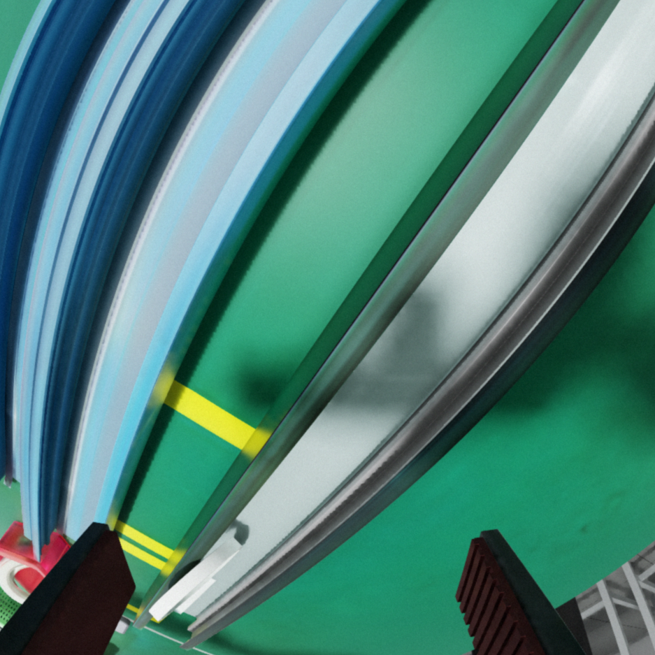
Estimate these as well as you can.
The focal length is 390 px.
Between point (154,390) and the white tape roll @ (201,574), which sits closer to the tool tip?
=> Point (154,390).
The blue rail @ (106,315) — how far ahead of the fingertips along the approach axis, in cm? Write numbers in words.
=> Ten centimetres.
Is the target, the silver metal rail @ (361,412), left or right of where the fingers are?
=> Right.
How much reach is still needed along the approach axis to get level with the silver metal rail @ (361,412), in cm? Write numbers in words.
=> Ten centimetres.
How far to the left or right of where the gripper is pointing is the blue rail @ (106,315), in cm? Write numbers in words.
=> Left by eleven centimetres.
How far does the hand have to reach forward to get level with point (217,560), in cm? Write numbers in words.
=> Nine centimetres.
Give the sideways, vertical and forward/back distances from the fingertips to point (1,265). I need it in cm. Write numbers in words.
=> Left by sixteen centimetres, up by eight centimetres, forward by eight centimetres.
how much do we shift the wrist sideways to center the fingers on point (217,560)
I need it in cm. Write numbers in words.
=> Left by five centimetres.
